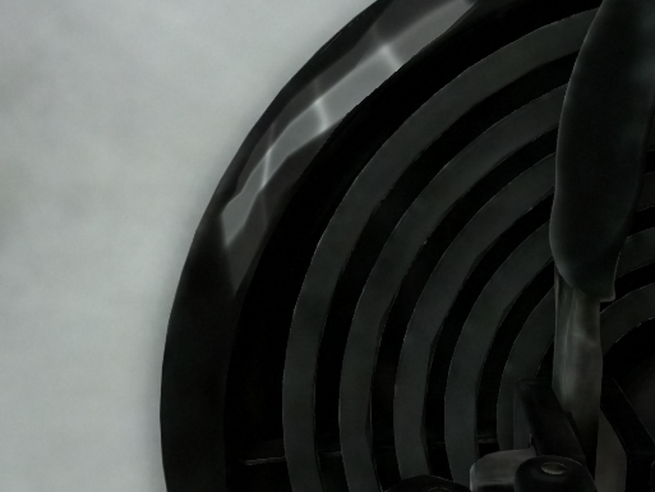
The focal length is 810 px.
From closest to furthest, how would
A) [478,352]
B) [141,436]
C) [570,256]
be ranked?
[570,256]
[478,352]
[141,436]

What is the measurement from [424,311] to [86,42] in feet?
0.310

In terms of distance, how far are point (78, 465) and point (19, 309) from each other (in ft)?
0.134

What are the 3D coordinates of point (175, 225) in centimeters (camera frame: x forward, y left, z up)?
(19.2, 3.4, 0.5)

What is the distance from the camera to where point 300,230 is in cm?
19.2

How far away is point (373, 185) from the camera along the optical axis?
0.174m

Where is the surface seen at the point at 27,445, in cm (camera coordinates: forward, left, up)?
(20.5, 7.3, -4.9)

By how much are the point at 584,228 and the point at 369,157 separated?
71 mm

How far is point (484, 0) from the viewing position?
17.0 centimetres

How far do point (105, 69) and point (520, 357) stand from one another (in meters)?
0.111

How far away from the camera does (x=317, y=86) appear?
0.178 metres

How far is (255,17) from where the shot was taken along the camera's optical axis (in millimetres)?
182

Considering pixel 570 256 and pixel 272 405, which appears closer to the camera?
pixel 570 256

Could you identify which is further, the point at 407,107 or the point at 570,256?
the point at 407,107

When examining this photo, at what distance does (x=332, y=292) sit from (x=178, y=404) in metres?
0.047

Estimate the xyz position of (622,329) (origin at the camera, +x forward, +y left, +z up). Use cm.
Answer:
(17.4, -6.5, -1.8)

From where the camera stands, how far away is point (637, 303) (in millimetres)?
173

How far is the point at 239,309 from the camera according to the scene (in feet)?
0.610

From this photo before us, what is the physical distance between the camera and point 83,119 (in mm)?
190

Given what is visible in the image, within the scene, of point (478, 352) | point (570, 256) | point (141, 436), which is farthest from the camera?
point (141, 436)

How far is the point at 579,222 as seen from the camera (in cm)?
13.0

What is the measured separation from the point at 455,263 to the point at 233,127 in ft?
0.191

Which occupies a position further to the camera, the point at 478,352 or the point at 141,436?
the point at 141,436
